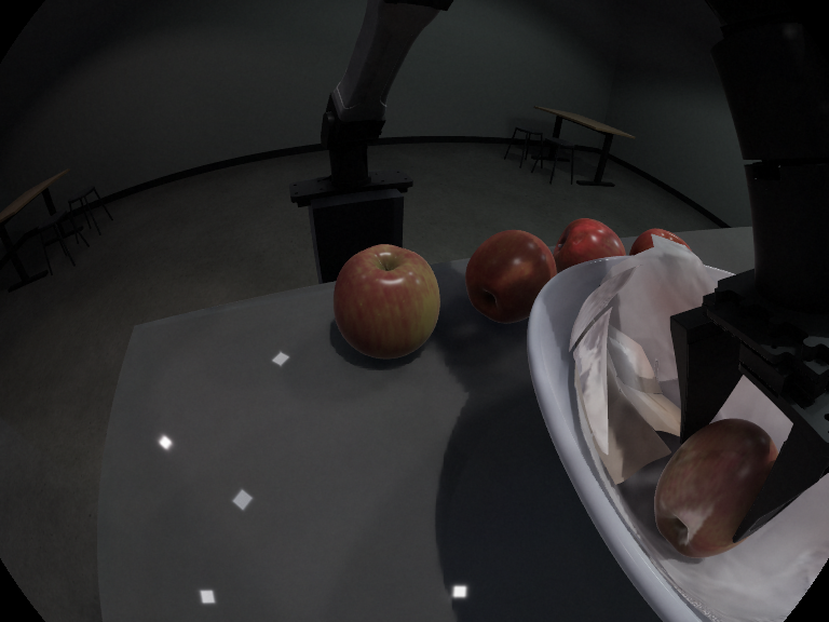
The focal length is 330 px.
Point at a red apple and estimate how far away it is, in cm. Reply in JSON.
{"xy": [516, 273], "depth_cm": 23.8}
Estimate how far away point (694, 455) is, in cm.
11.3
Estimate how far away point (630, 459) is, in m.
0.14
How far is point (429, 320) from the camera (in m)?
0.23
